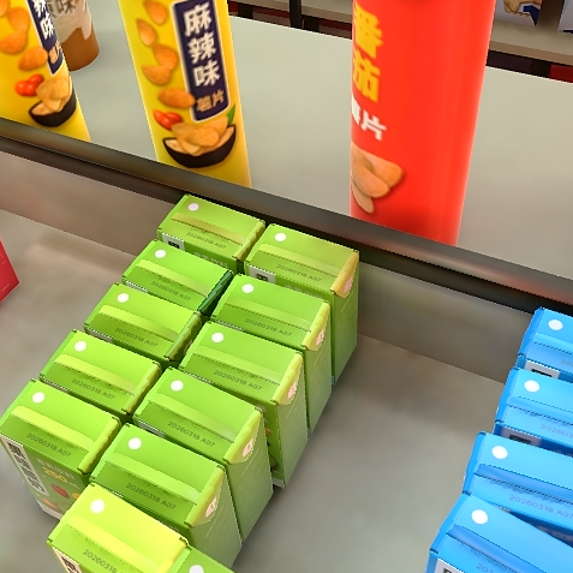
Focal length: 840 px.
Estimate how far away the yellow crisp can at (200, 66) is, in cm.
58.5
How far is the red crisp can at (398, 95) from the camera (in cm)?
50.9
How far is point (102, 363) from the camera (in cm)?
50.1
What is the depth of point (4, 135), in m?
0.664
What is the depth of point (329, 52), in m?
0.792
